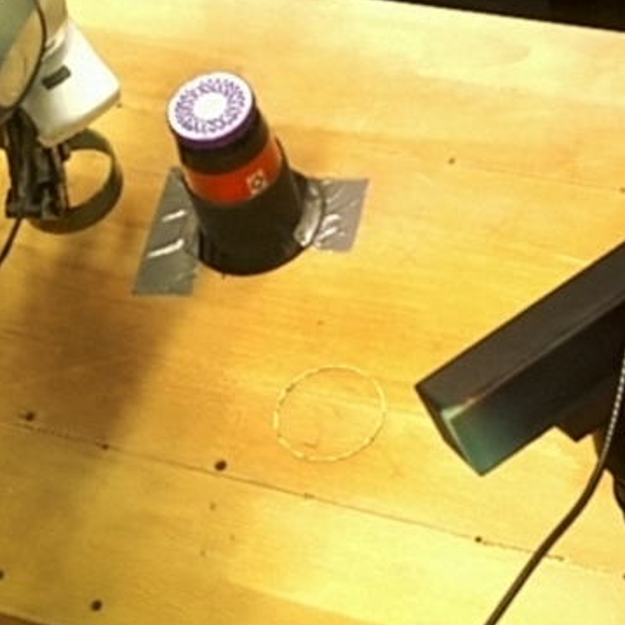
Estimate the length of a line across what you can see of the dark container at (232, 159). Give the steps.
Real size ~ 7.1 cm
Opposite edges: (185, 177), (276, 143)
Size in the image = sqrt((276 - 185)**2 + (177 - 143)**2) = 97 px
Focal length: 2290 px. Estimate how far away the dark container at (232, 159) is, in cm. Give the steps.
Depth = focal length * real size / size in the image = 2290 * 7.1 / 97 = 167.6 cm
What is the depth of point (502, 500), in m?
1.534
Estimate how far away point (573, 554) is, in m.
1.493
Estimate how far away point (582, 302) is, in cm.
101.1
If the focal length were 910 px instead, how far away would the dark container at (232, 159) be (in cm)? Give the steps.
Depth = focal length * real size / size in the image = 910 * 7.1 / 97 = 66.6 cm
